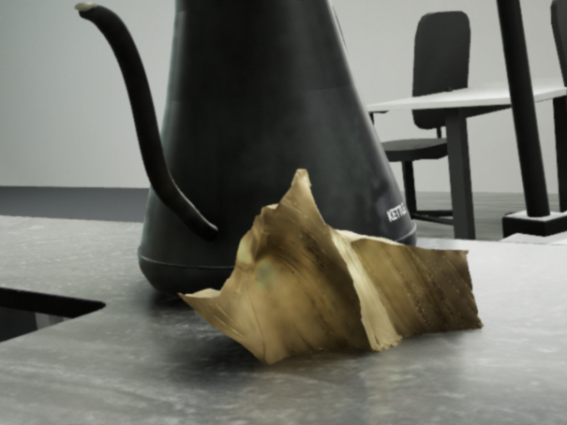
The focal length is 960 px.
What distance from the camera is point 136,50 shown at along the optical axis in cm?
39.9

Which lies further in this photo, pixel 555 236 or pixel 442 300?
pixel 555 236

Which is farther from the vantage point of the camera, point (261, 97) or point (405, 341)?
point (261, 97)

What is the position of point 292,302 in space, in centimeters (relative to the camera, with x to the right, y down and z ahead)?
(0.4, 3.6, 38.4)

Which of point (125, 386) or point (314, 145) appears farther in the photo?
point (314, 145)

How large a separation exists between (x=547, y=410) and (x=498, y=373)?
3.8 cm

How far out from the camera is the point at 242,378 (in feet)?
1.183

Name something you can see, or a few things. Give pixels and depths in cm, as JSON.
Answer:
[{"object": "crumpled paper", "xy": [387, 290], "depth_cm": 38.7}]

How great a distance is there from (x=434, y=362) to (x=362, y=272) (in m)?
0.049

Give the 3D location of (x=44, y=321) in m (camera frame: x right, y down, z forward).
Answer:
(-0.197, 0.090, 0.796)

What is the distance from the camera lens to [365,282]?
0.382 m

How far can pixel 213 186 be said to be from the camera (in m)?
0.470

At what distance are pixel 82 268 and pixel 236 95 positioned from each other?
0.632 ft

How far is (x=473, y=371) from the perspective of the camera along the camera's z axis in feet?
1.120

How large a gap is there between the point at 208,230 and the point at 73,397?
0.122 metres

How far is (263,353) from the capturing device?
373 millimetres

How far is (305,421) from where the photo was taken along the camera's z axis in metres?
0.311

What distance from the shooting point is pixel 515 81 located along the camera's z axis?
3.695 ft
